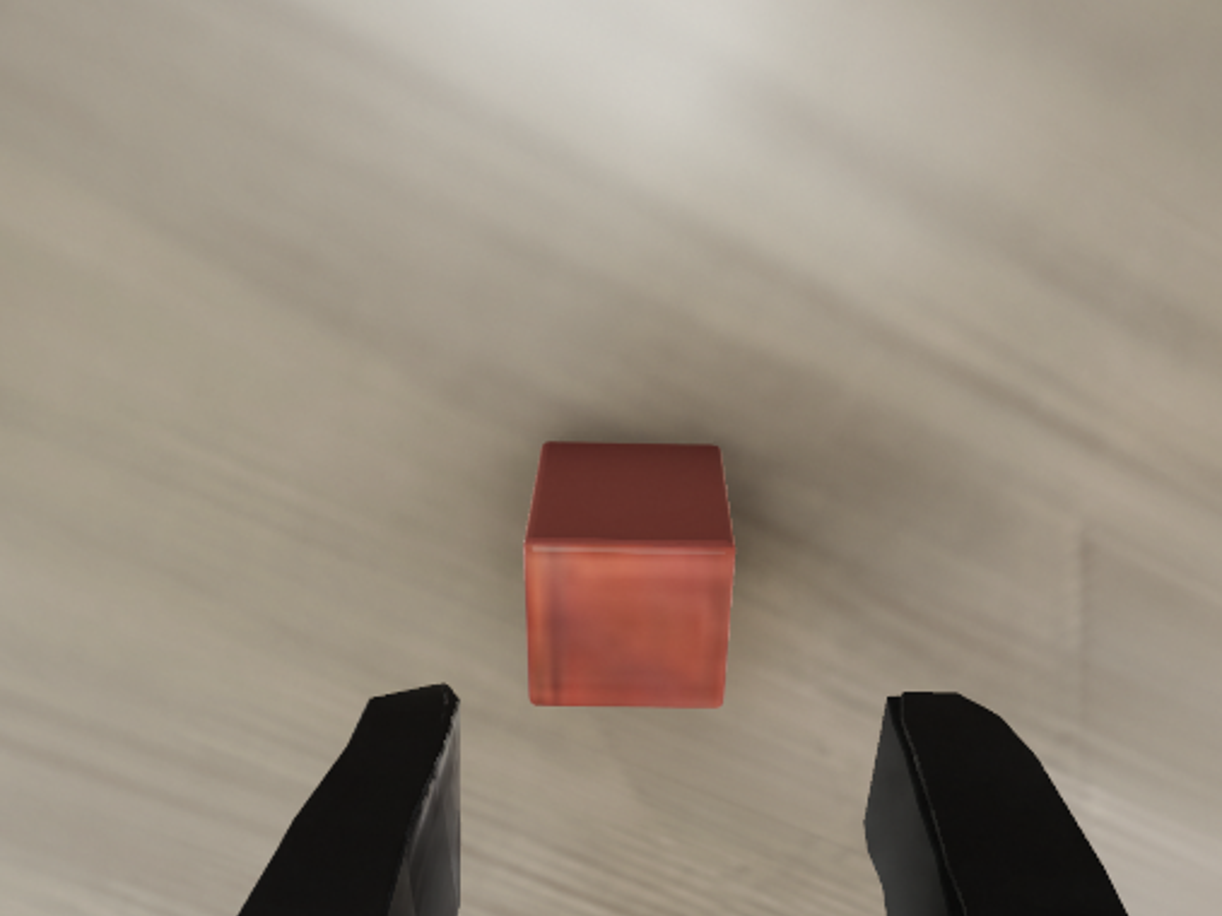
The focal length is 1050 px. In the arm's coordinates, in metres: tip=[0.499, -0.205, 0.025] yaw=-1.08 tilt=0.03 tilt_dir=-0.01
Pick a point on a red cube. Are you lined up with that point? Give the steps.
Red cube: pixel (603, 582)
Where the gripper would land: (667, 649)
Error right in the image ≈ -0.009 m
Error up in the image ≈ 0.011 m
Image right, in the arm's axes = (cos(yaw), sin(yaw)) = (cos(-1.08), sin(-1.08)) = (0.471, -0.882)
Image up, in the arm's axes = (-sin(yaw), cos(yaw)) = (0.882, 0.471)
Move = error right × image right + error up × image up = -0.009 × (0.471, -0.882) + 0.011 × (0.882, 0.471) = (0.005, 0.013) m
Goal = tip + move = (0.499, -0.205) + (0.005, 0.013) = (0.504, -0.192) m
Distance to move = √(0.005² + 0.013²) = 0.014 m
Lined up (within 0.02 m)? 0.014 < 0.02, so yes
